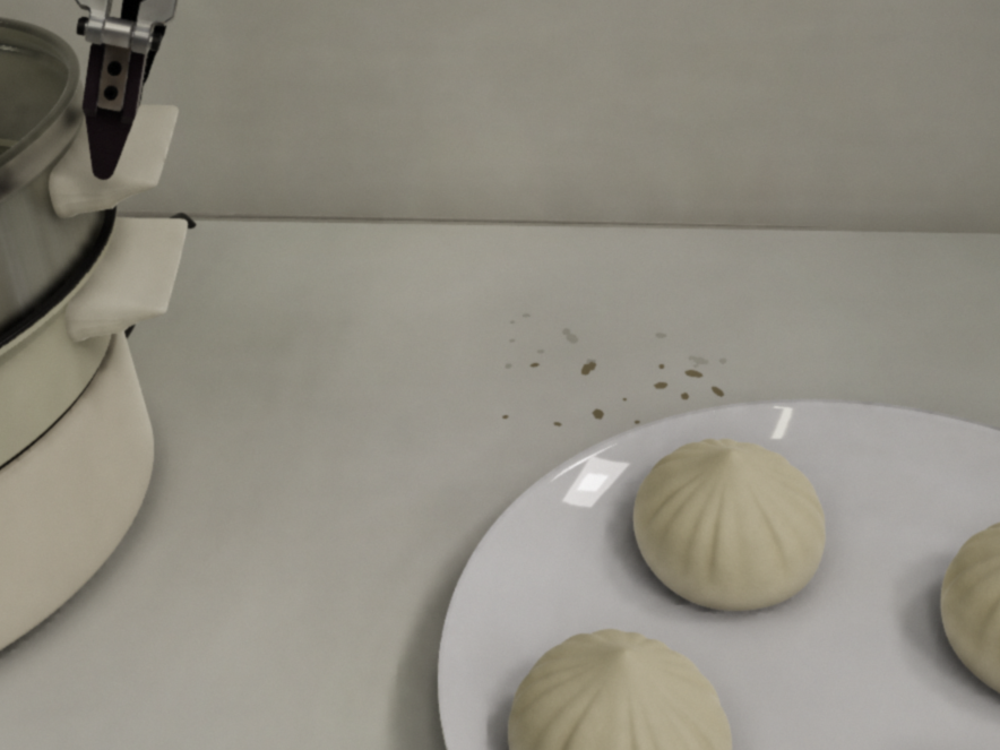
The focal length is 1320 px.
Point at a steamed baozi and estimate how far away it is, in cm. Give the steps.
Position in the image: (604, 713)
Endpoints: (508, 738), (731, 738)
Span in the image = 731 - 508 = 223 px
Physical span: about 7.6 cm
Distance from the camera = focal length * physical span / span in the image = 1320 * 7.6 / 223 = 45.0 cm
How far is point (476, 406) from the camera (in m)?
0.688
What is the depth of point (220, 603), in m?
0.586
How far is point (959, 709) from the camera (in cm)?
48.2
